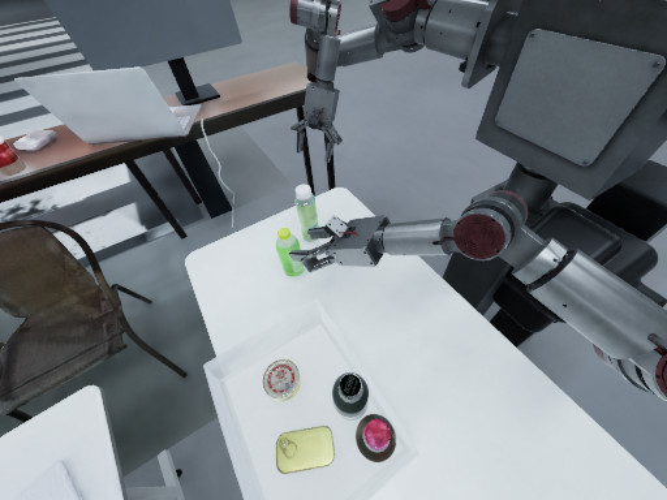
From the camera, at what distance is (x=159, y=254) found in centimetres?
189.9

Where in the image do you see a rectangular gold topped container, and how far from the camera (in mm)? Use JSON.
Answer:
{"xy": [302, 457], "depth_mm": 474}

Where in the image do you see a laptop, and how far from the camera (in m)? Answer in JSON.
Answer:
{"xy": [98, 116], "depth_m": 0.901}

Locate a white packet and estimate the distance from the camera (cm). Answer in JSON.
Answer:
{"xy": [37, 141], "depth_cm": 100.4}

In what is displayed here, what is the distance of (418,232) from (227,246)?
0.648m

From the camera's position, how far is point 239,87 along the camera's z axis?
126.8 centimetres

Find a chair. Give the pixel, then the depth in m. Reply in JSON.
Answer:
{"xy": [70, 322], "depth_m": 1.159}

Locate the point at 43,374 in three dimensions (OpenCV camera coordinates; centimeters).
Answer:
(-104.5, 44.8, 101.1)

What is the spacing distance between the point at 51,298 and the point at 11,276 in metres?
0.157

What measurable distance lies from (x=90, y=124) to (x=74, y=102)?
0.276 ft

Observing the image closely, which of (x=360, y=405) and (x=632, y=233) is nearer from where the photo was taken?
(x=360, y=405)

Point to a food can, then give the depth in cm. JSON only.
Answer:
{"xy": [288, 374], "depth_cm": 57.8}

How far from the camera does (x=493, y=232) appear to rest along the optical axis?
326 mm

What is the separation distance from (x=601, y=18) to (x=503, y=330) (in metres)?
1.166

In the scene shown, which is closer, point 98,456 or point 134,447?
point 98,456

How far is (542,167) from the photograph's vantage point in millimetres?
571

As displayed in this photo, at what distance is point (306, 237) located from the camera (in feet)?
2.707

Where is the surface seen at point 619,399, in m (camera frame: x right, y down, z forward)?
(1.243, 0.648, 1.219)

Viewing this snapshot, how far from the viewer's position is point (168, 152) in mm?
1885

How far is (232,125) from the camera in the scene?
1.141 metres

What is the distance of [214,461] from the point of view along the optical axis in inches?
45.76

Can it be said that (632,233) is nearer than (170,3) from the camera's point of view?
Yes
